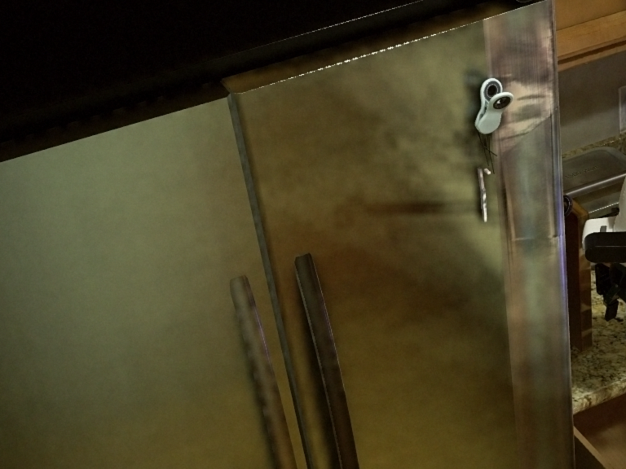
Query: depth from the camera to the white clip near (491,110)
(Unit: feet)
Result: 5 feet
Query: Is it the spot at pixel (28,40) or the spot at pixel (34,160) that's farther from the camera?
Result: the spot at pixel (28,40)
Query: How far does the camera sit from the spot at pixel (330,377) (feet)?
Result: 5 feet
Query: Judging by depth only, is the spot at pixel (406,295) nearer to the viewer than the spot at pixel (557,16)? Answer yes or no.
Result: yes
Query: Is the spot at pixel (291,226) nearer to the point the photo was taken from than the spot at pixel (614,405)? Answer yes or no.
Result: yes
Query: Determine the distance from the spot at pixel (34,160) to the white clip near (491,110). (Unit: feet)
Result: 2 feet
